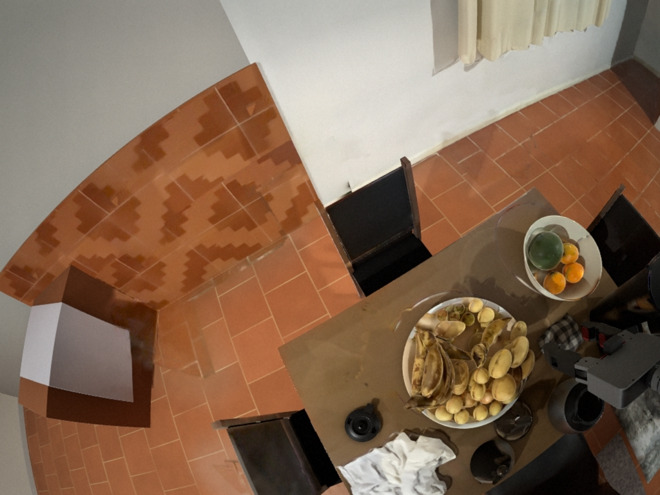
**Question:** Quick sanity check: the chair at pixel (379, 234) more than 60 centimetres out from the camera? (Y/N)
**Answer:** Y

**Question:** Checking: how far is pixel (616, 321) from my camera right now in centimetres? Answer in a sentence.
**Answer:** From the look of it, pixel (616, 321) is 50.2 centimetres from the camera.

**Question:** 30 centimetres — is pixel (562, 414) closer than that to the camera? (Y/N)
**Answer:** N

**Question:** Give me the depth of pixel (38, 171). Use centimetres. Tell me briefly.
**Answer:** The z-distance from the camera to pixel (38, 171) is 82.5 centimetres.

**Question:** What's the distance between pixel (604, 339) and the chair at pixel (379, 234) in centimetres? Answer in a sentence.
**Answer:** A straight line from pixel (604, 339) to the chair at pixel (379, 234) would be 77.9 centimetres long.

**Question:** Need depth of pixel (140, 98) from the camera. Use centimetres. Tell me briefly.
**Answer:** The camera sees pixel (140, 98) at a depth of 89.2 centimetres.

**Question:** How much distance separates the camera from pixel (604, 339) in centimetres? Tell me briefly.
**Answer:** Pixel (604, 339) appears at a camera distance of 47.1 centimetres.

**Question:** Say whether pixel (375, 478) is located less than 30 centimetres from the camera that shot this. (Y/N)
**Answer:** N

